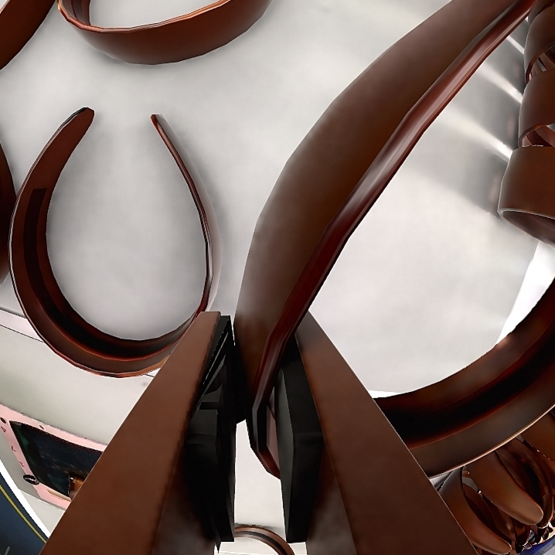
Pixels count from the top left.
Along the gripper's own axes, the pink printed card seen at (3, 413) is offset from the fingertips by 29 cm to the left, 16 cm down and 13 cm forward.
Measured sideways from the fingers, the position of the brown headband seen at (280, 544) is 3 cm to the right.
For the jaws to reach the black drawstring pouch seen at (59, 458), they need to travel 23 cm to the left, 22 cm down and 13 cm forward.
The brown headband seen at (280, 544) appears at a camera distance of 28 cm.
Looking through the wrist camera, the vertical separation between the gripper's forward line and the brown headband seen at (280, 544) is 37 cm down.
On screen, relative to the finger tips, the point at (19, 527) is lower.
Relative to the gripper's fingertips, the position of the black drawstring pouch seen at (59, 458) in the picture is lower.
